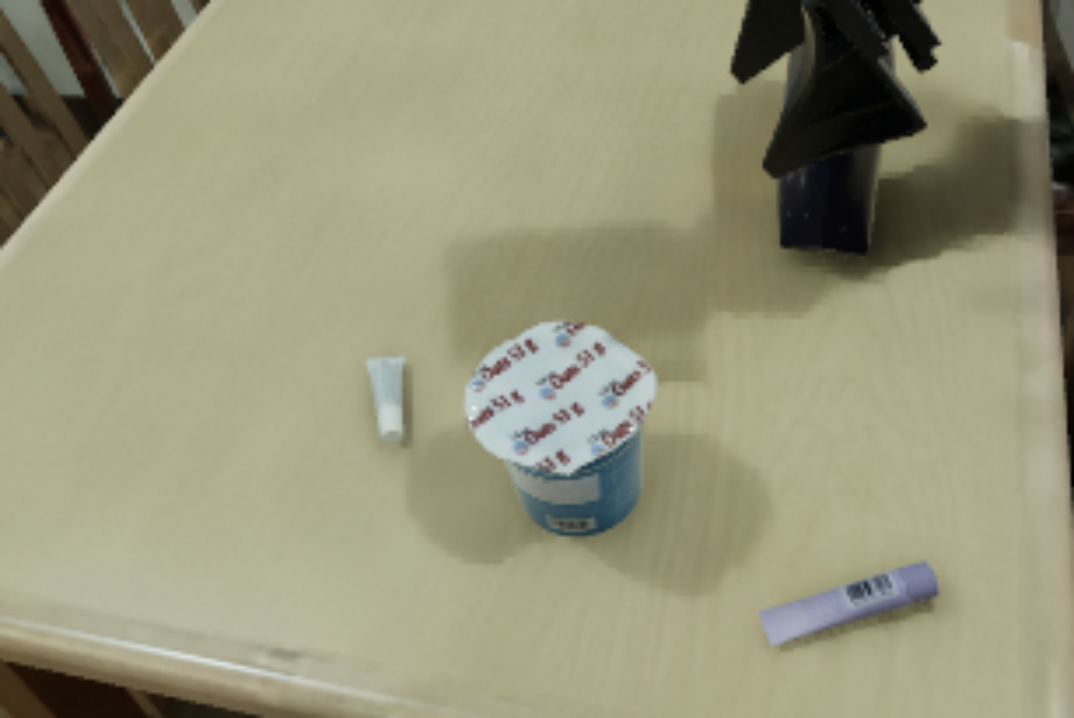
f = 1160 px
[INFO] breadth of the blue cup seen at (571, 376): 9 cm
